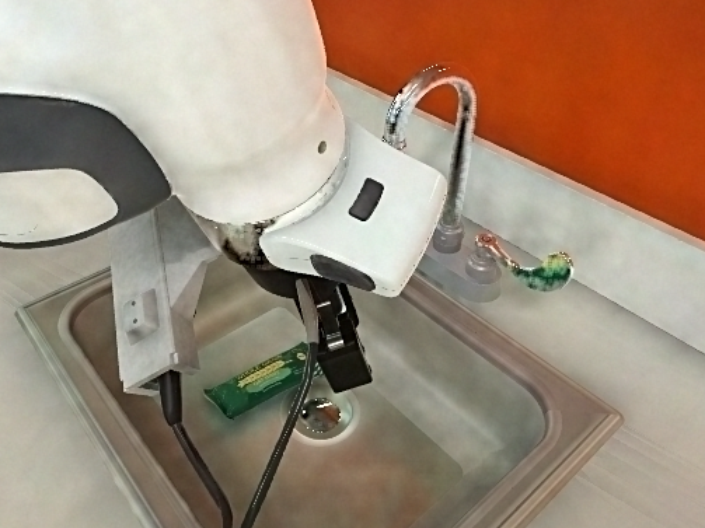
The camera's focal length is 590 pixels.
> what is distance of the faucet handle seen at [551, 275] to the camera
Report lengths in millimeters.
Around 540 mm
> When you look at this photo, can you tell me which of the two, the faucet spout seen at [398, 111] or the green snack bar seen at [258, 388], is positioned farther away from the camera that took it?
The green snack bar
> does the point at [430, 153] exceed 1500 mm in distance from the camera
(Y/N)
N
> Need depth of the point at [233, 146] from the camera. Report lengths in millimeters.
Around 211 mm
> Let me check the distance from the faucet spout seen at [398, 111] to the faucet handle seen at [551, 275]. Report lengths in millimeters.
Around 201 mm
